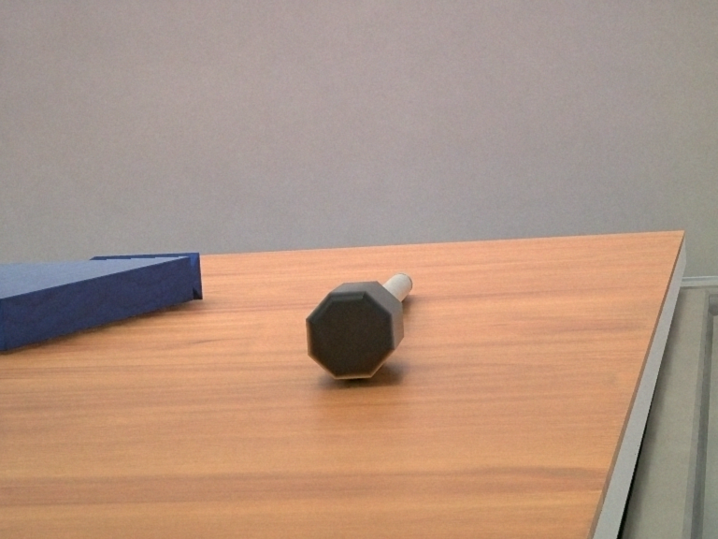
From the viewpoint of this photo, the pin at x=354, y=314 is 38 cm away.
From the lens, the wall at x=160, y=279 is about 54 cm away.
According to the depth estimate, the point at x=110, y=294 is 52 cm from the camera.
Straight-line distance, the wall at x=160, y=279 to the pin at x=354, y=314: 18 cm.
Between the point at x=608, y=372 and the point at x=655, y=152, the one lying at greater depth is the point at x=655, y=152.
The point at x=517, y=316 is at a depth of 48 cm.
